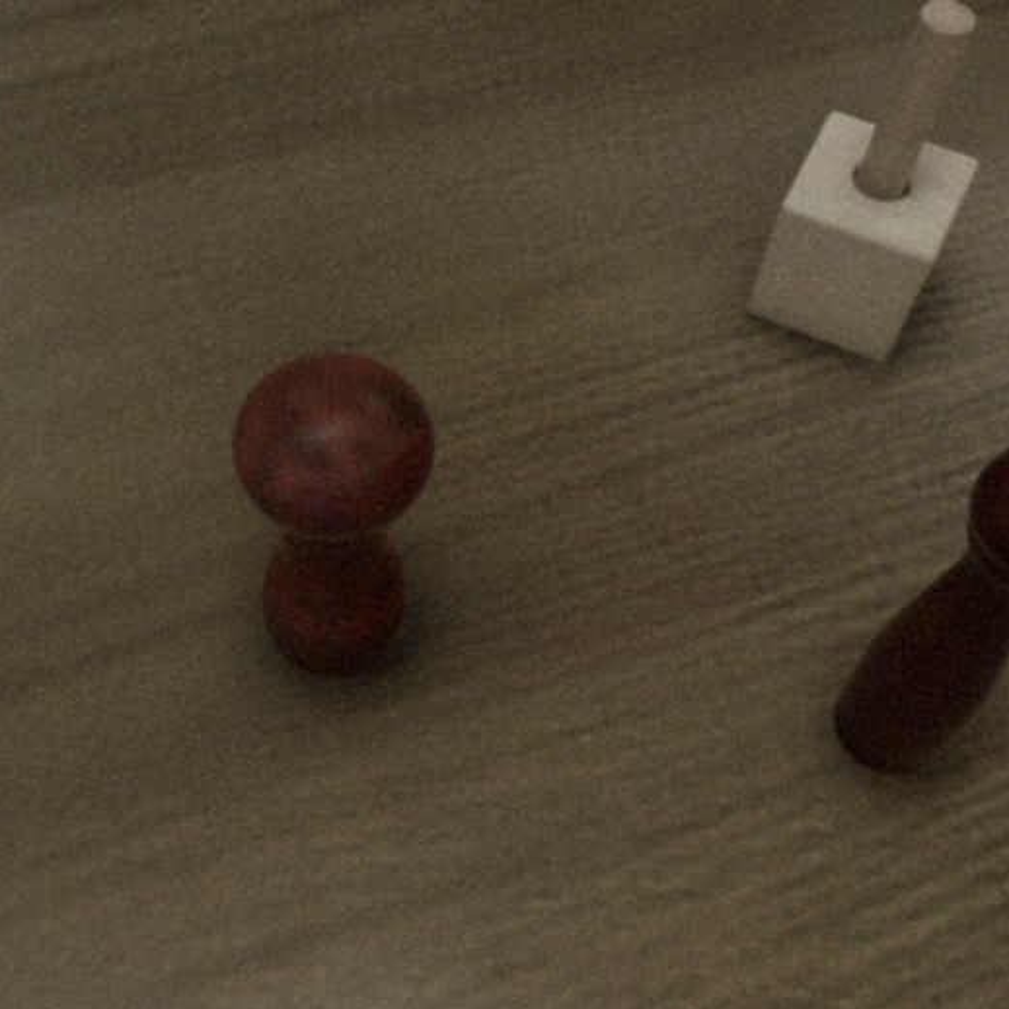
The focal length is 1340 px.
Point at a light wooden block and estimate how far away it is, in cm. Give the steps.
Position in the image: (869, 275)
Edges: (783, 199), (931, 267)
Size in pixels = sqrt((931 - 783)**2 + (267 - 199)**2) = 163 px
Real size ~ 2.8 cm
Depth = focal length * real size / size in pixels = 1340 * 2.8 / 163 = 23.0 cm
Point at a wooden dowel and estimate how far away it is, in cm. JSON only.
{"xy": [895, 162], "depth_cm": 23.5}
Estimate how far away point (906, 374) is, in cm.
25.7
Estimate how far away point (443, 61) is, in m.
0.30
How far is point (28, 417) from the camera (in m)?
0.24
